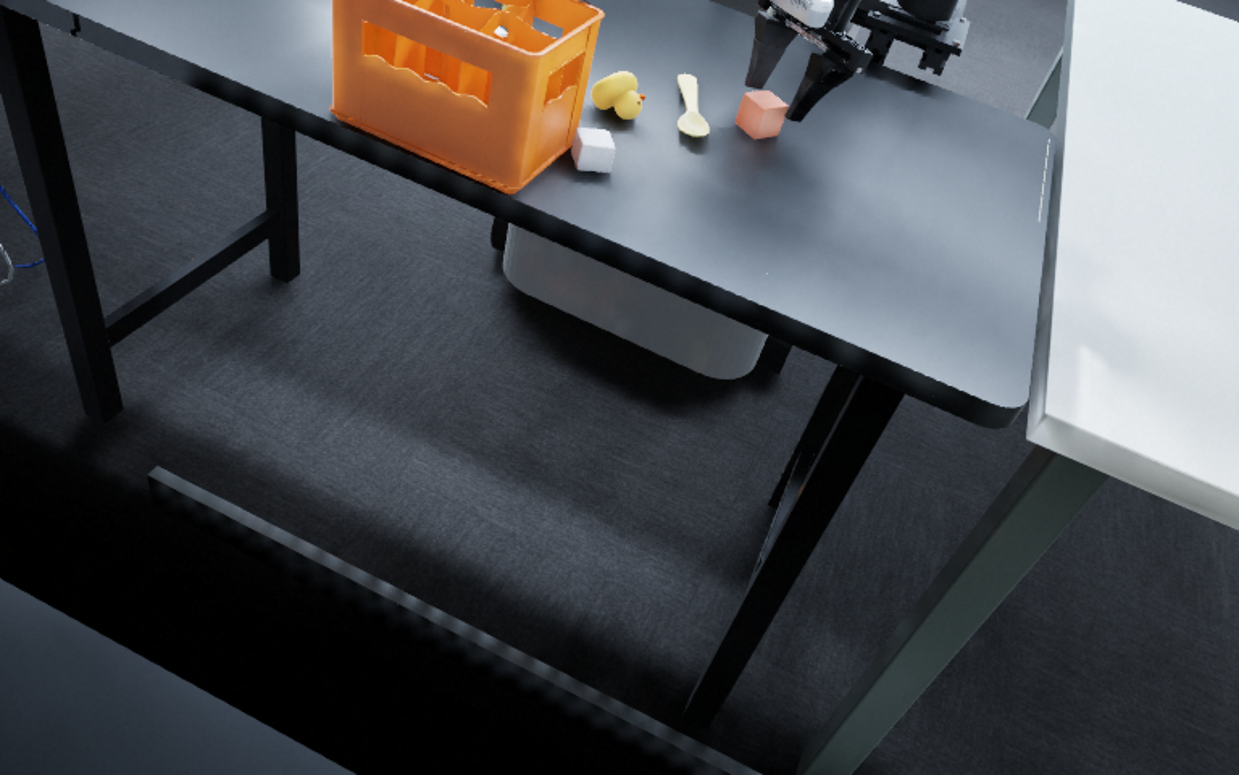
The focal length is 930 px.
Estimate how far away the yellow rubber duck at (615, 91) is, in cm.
87.1
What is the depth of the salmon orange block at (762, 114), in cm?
101.1
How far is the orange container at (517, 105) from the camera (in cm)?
81.1
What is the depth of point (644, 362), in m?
1.80
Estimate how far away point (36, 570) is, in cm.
123.8
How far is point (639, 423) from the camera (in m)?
1.68
